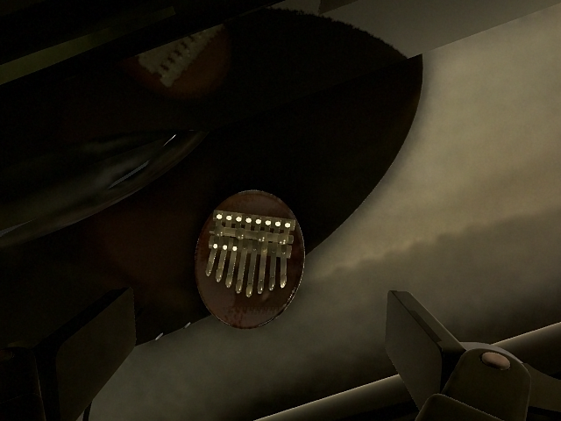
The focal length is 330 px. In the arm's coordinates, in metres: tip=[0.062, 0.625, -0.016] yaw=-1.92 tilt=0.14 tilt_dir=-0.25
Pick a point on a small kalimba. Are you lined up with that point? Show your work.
Small kalimba: at (253, 234)
Going straight down, the gripper lands at: (267, 275)
Error right in the picture ≈ -0.006 m
Error up in the picture ≈ 0.021 m
Picture right, in the arm's axes = (cos(yaw), sin(yaw)) = (cos(-1.92), sin(-1.92)) = (-0.342, -0.940)
Picture up, in the arm's axes = (-sin(yaw), cos(yaw)) = (0.940, -0.342)
Move = error right · picture right + error up · picture up = -0.006 · (-0.342, -0.940) + 0.021 · (0.940, -0.342) = (0.022, -0.002) m
Goal = tip + move = (0.062, 0.625) + (0.022, -0.002) = (0.084, 0.623) m
Length of the move = √(0.022² + (-0.002)²) = 0.022 m
Lined up (within 0.02 m)? 0.022 ≥ 0.02, so no
